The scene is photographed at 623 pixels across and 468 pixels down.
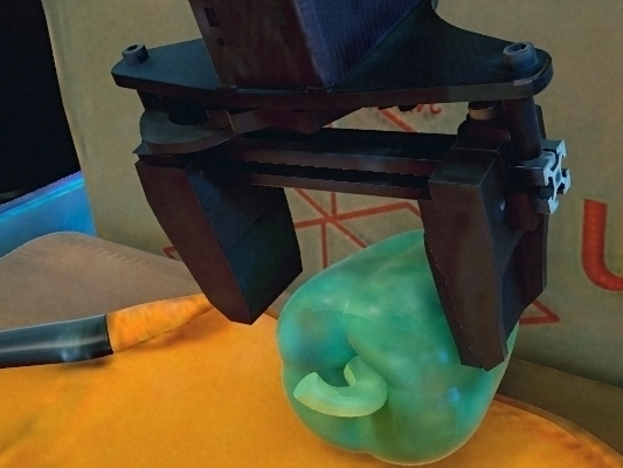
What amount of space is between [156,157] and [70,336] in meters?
0.096

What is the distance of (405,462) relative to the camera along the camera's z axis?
213 mm

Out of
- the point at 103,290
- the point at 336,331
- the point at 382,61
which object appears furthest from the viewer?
the point at 103,290

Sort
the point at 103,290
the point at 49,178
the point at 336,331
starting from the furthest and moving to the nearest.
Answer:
the point at 49,178, the point at 103,290, the point at 336,331

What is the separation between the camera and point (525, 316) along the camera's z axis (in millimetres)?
250

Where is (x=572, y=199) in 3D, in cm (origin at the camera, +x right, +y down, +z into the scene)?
(6.1, -0.8, 22.7)

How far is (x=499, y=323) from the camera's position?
0.615ft

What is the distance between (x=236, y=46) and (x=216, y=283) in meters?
0.067

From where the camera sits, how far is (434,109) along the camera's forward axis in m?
0.244

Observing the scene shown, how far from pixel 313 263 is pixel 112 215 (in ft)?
0.333

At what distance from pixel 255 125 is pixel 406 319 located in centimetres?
5.1

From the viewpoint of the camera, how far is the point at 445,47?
0.178 metres

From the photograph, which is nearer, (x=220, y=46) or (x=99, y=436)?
(x=220, y=46)

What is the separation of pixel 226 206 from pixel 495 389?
0.239 ft

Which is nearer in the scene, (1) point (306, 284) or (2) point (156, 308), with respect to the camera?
(1) point (306, 284)

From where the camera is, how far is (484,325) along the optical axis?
18.8 cm

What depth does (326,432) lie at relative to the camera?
22.1cm

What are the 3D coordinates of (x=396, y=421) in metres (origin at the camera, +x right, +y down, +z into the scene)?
(0.018, 0.040, 0.207)

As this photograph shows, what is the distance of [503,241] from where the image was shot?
0.177 meters

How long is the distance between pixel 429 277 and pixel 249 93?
5.8cm

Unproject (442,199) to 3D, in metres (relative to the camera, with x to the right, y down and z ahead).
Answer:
(0.023, -0.006, 0.173)

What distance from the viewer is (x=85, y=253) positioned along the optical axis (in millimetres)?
357

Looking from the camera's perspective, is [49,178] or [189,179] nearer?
[189,179]
